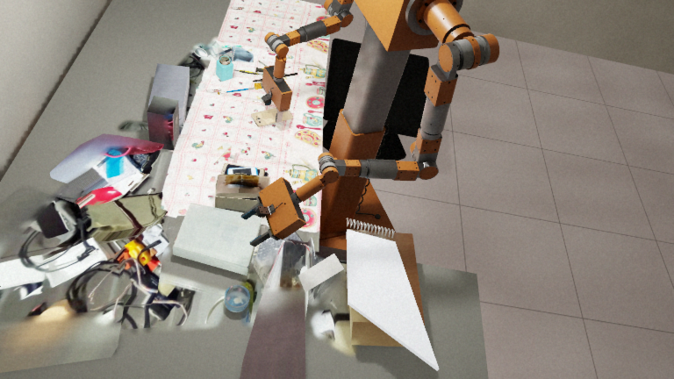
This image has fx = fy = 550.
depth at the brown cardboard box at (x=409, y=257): 1.8 meters.
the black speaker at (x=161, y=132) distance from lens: 1.9 meters.
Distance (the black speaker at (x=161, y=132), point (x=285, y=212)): 0.7 meters.
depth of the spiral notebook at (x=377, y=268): 1.7 meters.
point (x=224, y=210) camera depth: 1.8 meters.
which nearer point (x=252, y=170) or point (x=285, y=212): Point (x=285, y=212).
